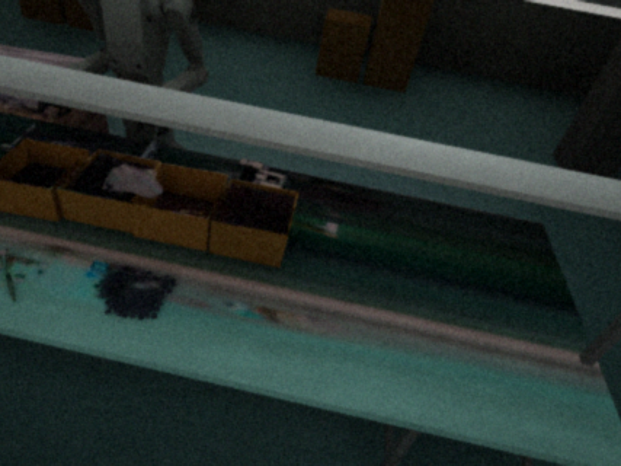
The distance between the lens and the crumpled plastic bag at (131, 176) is 1.8m.
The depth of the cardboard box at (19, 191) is 1.8m.
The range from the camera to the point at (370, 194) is 2.4m.
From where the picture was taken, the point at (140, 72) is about 2.2m away.
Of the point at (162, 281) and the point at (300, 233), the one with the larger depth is the point at (300, 233).
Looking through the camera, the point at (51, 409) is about 2.0m away.
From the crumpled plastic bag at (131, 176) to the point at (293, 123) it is 0.7m.
